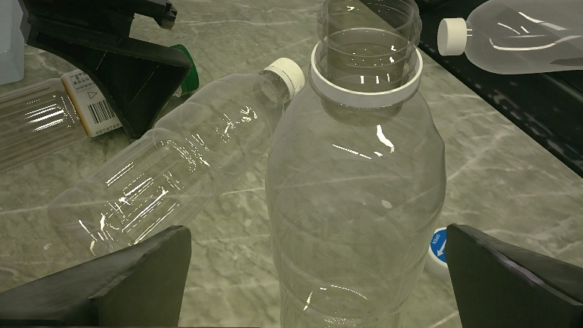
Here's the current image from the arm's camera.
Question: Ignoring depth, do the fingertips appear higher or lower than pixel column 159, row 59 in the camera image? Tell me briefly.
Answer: The fingertips are lower in the camera image.

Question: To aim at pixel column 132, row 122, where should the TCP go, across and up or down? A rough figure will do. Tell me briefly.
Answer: That's 5 inches to the left and 2 inches up.

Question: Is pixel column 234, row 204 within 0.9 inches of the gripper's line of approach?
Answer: No.

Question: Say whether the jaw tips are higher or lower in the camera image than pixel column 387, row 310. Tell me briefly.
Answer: The jaw tips are higher in the camera image.

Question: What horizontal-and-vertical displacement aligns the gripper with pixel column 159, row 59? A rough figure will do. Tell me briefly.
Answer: It needs 4 inches to the left and 3 inches up.

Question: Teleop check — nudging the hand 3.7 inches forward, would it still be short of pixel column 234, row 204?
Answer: Yes.

